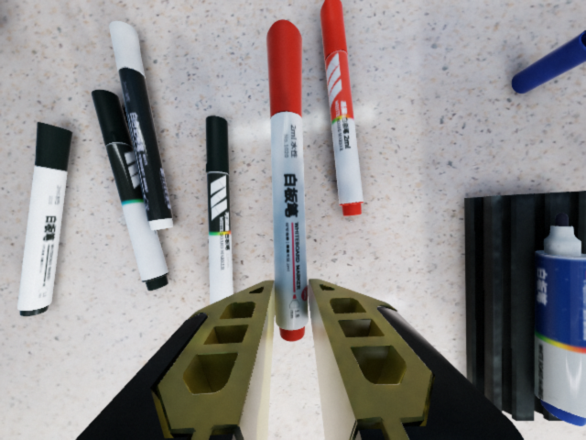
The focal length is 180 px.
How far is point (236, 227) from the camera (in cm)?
14.0
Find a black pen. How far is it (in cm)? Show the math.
Pixel: (143, 159)
Edge pixels: (130, 67), (162, 229)
Span in the image = sqrt((162 - 130)^2 + (229 - 67)^2) = 165 px
Physical span ≈ 11.3 cm
Depth = focal length * physical span / span in the image = 180 * 11.3 / 165 = 12.3 cm
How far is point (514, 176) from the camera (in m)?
0.130
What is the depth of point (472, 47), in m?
0.128
